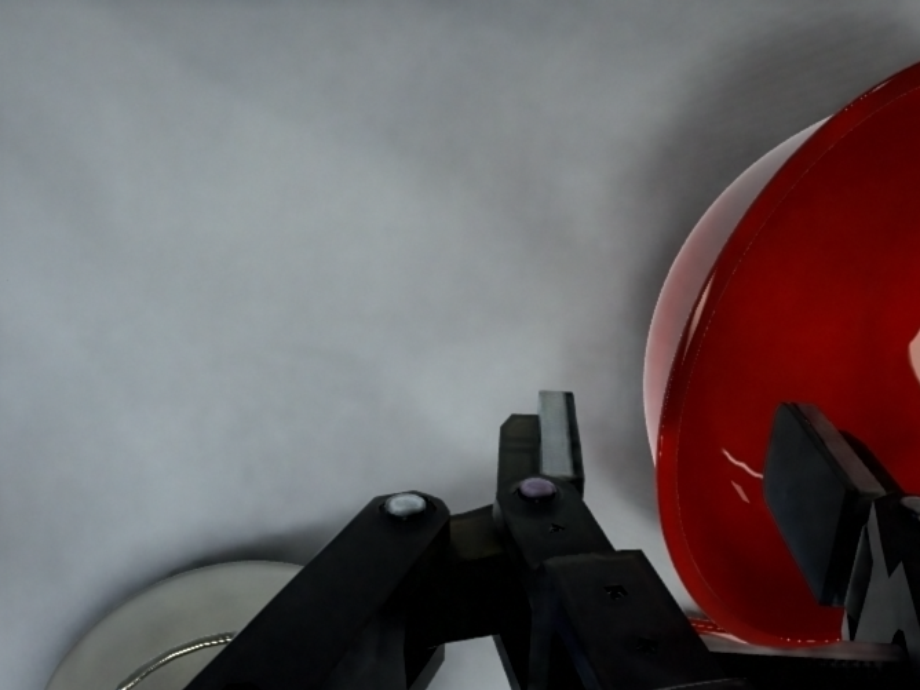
Q1. Robot, how far up or down in your own frame do you need to shift to line up with the surface at (13, 179)?
A1. Target offset 0.048 meters up.

Q2. How far to the side of the end effector does the surface at (398, 181) lie?
A2. Roughly 0.056 meters left for the surface at (398, 181).

Q3. Tell me how far into the scene the surface at (13, 179) sits, measured from the camera.
A3. About 0.166 meters.

Q4. Is the gap between the fingertips and the surface at (156, 602) smaller than 0.05 meters? True or false?
A4. false

Q5. Figure out whether the surface at (13, 179) lies left or right of the hand.
A5. Left, judging by the image.

Q6. From the camera's perspective on the wrist, up or down to point at the surface at (398, 181)?
A6. Shift up.

